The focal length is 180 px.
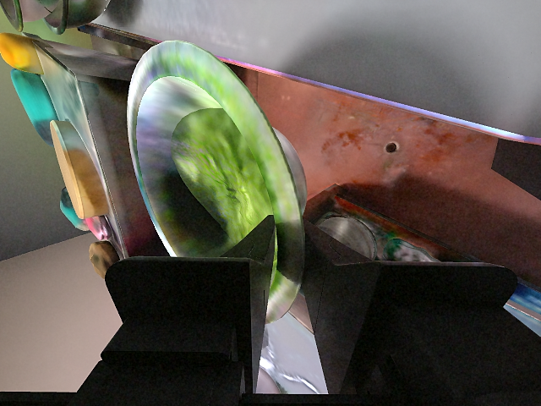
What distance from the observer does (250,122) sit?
7.4 cm

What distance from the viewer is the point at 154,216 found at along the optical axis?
0.631ft

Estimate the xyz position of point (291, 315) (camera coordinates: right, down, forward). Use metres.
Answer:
(0.035, 0.193, 0.315)

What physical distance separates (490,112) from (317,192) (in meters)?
0.98

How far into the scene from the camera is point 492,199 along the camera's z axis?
0.66m

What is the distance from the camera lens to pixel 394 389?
0.03 meters

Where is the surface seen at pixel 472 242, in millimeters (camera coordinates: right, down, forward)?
(804, 156, 732)

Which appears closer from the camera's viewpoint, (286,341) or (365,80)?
(365,80)

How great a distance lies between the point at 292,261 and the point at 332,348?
34 mm

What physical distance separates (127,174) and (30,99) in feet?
2.04

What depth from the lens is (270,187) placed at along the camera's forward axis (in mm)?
78

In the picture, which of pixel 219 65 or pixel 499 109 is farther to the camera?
pixel 499 109

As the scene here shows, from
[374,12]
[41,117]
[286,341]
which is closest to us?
[374,12]

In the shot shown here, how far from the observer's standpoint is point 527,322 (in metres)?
0.53

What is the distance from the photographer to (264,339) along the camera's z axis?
1.309ft

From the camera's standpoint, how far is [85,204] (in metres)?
0.82

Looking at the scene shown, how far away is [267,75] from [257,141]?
1.19 m
